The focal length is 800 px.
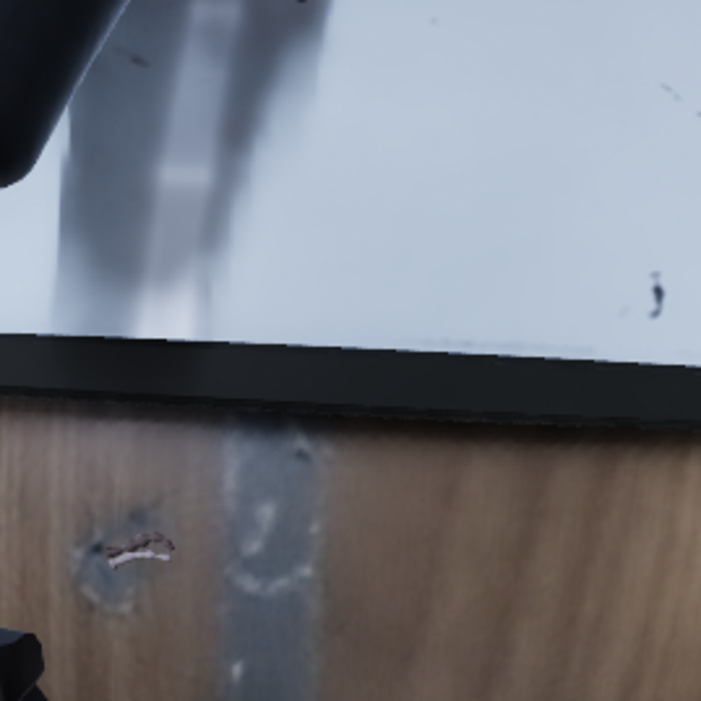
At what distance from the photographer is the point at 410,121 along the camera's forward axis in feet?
0.442

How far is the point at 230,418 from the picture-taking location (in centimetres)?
14.5

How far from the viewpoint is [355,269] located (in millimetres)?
134

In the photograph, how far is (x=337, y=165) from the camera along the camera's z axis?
0.444 ft

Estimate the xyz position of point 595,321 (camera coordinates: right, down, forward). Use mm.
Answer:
(41, -5, 130)

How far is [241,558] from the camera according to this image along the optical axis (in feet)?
0.469

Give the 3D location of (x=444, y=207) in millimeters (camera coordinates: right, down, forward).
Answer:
(16, -24, 133)

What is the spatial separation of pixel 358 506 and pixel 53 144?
8.7 centimetres

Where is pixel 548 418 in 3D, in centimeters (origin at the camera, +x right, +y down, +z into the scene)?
(3.3, 1.1, 13.0)

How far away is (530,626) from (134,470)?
3.10 inches

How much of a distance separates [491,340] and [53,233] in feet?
0.264

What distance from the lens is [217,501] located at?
5.67 inches

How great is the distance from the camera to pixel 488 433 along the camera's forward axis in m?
0.141

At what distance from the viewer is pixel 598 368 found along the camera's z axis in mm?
129

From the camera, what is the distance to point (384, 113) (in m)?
0.135
